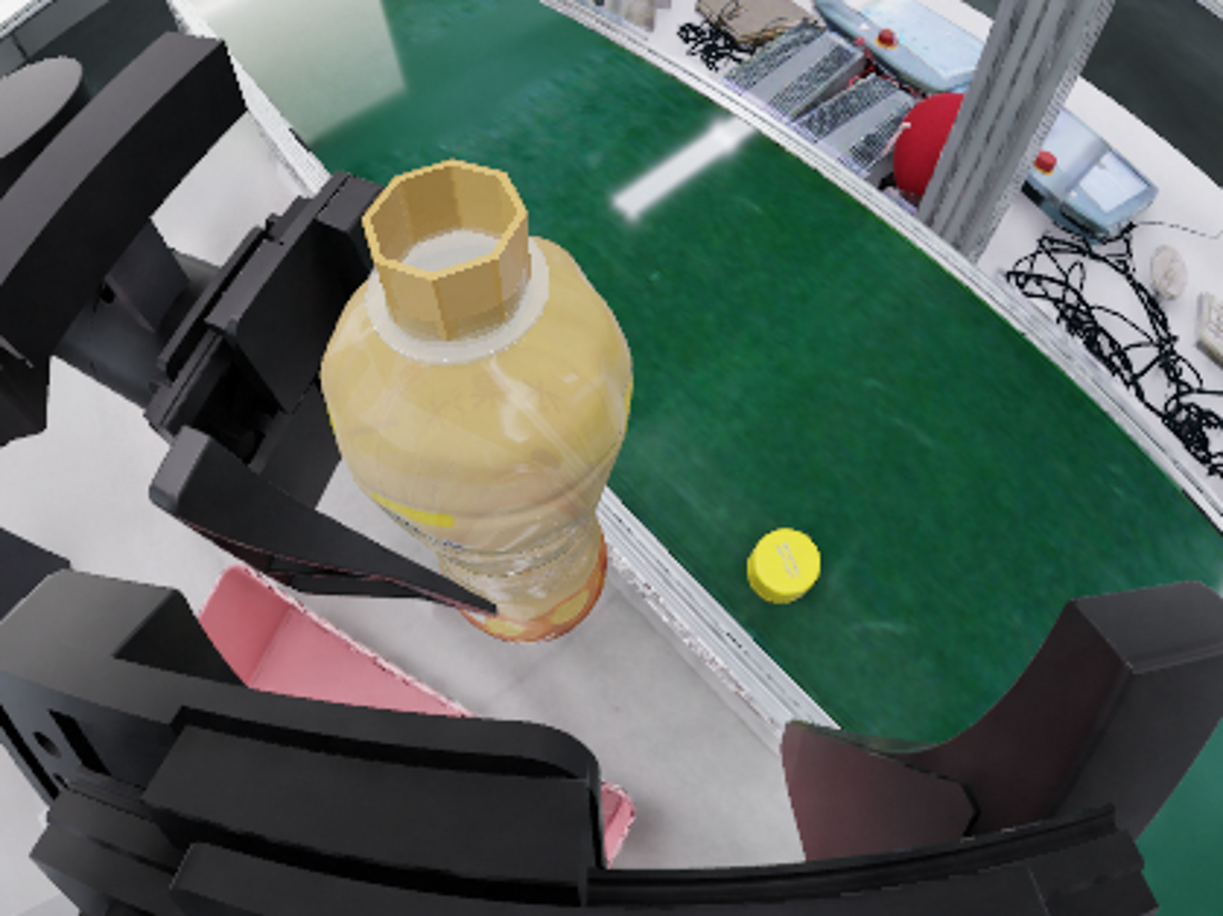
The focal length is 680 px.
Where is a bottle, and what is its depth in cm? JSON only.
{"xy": [497, 322], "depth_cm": 10.8}
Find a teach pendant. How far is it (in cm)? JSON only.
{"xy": [941, 48], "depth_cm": 83.8}
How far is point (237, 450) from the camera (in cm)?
17.7
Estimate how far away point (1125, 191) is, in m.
0.786
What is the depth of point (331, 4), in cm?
56.4
